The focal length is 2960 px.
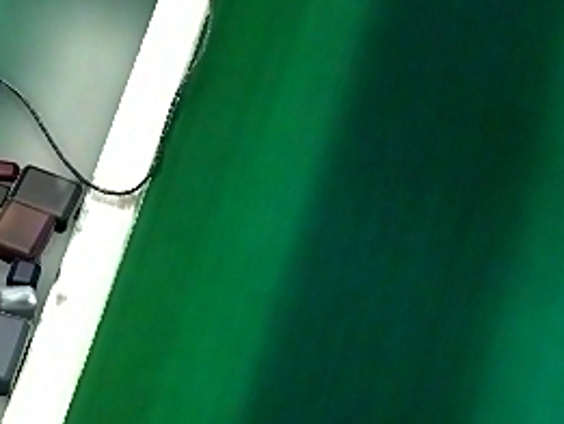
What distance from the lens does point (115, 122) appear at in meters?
2.632

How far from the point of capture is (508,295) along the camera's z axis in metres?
2.593

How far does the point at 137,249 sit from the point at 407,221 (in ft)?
0.810

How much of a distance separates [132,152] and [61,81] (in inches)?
4.05

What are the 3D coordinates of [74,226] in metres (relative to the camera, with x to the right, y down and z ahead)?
(-0.180, 0.012, 2.560)

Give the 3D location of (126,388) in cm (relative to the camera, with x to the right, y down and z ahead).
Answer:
(-13.0, 14.7, 246.9)

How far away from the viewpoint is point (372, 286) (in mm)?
2575

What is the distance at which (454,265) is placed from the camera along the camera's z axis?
2604 mm

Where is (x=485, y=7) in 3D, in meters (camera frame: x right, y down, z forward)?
(0.192, -0.193, 2.799)

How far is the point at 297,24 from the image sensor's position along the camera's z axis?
2.748 metres

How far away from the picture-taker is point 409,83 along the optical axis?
2.726m

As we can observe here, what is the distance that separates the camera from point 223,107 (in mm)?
2673

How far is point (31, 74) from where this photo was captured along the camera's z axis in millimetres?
2657

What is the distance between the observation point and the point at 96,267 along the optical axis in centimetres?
253.1
